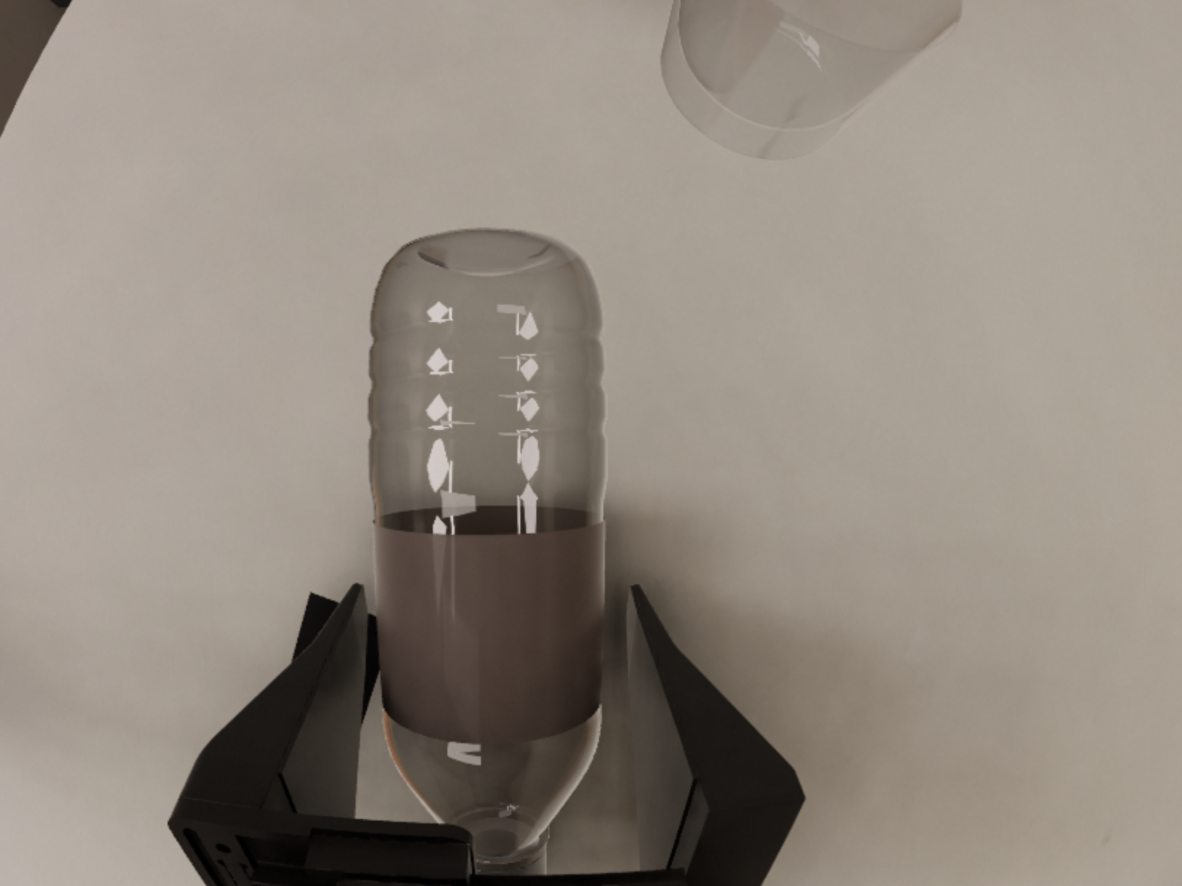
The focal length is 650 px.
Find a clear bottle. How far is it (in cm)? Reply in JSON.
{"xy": [499, 420], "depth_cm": 12.9}
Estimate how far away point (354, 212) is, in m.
0.181
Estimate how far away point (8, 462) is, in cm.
19.3
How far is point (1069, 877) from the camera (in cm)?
20.0
